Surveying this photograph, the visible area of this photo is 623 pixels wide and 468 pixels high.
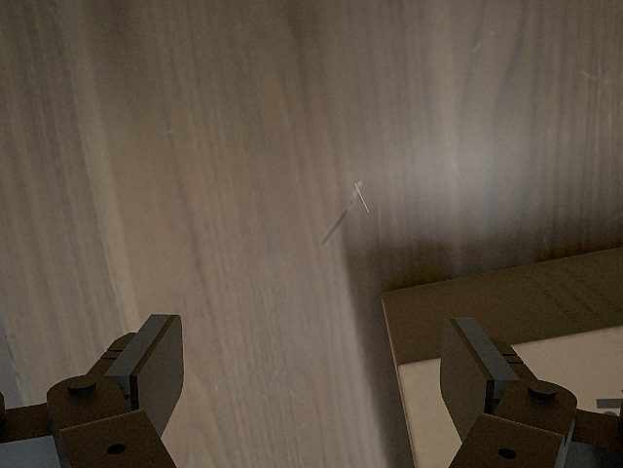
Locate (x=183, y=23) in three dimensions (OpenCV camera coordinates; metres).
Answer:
(-0.062, -0.101, 0.281)

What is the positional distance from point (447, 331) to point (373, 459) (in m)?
0.213

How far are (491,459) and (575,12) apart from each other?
257 millimetres

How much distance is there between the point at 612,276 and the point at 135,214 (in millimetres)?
232

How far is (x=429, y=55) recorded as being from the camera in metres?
0.280

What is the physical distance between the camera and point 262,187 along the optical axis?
29.8 centimetres

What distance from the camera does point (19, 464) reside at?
10.0 cm

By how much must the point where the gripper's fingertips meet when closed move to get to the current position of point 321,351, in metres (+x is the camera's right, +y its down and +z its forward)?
(0.005, 0.033, 0.165)

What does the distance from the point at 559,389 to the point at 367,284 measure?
0.200 meters

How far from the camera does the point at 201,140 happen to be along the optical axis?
29.4cm

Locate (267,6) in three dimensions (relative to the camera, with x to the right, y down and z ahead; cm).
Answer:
(-2.1, -10.8, 27.8)

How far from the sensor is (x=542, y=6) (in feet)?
0.898

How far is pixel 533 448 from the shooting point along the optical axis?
0.266ft

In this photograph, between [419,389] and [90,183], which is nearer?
[419,389]

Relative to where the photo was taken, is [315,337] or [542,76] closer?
[542,76]

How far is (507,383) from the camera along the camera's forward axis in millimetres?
114

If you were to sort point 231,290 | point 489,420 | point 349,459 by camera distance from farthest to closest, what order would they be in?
point 349,459
point 231,290
point 489,420

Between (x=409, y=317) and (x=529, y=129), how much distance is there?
11.1 cm

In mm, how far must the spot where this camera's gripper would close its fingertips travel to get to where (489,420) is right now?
70

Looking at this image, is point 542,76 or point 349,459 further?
point 349,459

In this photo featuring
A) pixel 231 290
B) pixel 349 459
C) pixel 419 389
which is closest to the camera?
pixel 419 389

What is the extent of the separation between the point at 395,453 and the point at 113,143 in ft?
0.748

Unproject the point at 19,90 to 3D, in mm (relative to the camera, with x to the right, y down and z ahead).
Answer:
(-145, -72, 291)

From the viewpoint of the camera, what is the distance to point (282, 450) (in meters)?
0.333

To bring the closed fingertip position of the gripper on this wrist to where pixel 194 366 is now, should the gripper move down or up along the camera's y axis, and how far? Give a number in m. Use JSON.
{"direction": "down", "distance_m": 0.042}

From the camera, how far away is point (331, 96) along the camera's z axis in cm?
28.6

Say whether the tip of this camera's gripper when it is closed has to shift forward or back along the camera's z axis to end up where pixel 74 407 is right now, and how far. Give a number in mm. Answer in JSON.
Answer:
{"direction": "back", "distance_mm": 52}
